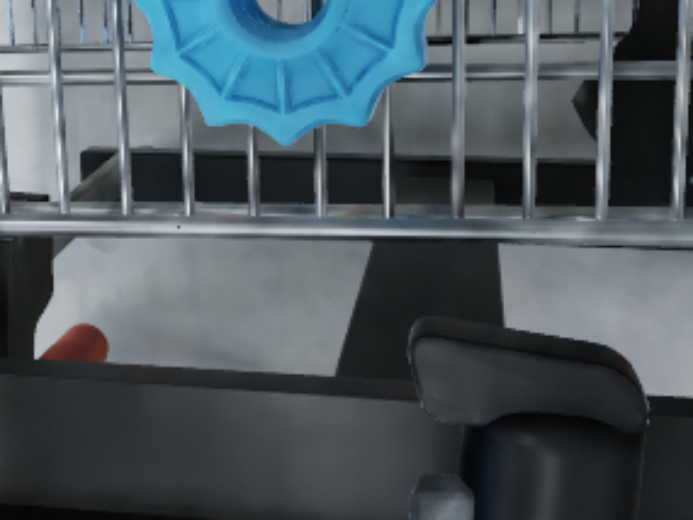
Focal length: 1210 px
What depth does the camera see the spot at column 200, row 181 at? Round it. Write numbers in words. One hundred one centimetres.
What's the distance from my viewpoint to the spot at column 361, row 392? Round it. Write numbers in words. Thirty-four centimetres.
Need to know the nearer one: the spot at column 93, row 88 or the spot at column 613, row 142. The spot at column 613, row 142.
